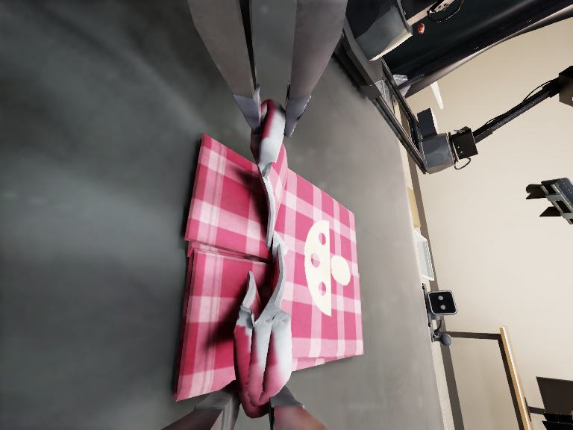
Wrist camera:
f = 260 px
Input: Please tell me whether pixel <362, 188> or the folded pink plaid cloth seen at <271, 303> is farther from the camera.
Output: Pixel <362, 188>
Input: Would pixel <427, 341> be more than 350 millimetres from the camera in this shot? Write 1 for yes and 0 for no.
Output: 1
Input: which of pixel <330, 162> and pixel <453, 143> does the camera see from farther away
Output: Pixel <453, 143>
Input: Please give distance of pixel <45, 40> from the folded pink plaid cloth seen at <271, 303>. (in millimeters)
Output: 176 millimetres
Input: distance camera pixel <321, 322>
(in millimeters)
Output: 229 millimetres
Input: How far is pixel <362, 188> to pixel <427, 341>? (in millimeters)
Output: 333 millimetres
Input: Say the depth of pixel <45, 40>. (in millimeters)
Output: 134 millimetres
